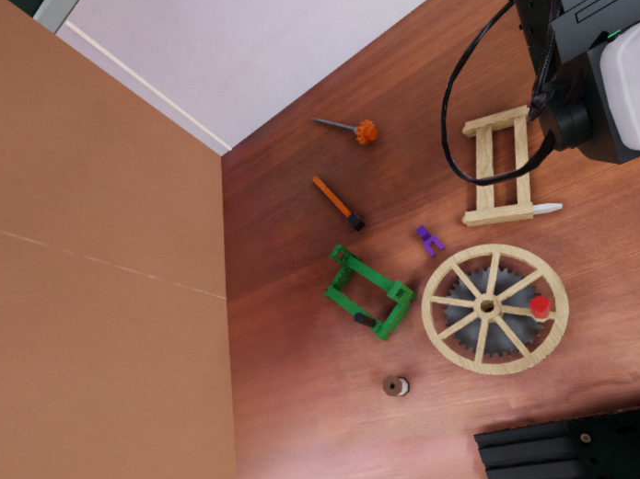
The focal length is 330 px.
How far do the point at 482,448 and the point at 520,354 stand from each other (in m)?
0.12

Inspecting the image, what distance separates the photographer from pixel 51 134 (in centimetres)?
53.8

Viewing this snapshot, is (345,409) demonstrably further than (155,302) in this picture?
No

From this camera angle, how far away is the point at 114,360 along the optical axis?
44.8cm

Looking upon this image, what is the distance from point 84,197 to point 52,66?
23.7 centimetres

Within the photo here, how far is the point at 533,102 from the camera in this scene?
0.22m

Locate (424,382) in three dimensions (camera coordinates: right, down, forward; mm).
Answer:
(138, 191, 412)

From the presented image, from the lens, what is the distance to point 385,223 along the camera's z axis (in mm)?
543

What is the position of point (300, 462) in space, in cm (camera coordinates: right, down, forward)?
(-2.9, 34.0, 45.9)

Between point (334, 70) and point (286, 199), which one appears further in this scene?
point (334, 70)

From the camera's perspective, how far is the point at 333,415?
18.16 inches

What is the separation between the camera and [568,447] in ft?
0.98

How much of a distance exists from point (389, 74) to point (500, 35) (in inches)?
7.29

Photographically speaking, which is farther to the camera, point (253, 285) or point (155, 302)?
point (253, 285)

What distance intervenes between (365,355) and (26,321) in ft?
1.41

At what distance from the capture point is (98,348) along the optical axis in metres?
0.44

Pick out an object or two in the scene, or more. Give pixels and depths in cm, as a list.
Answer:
- wheel (504, 289): 39.0 cm

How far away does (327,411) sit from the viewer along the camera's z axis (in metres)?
0.47
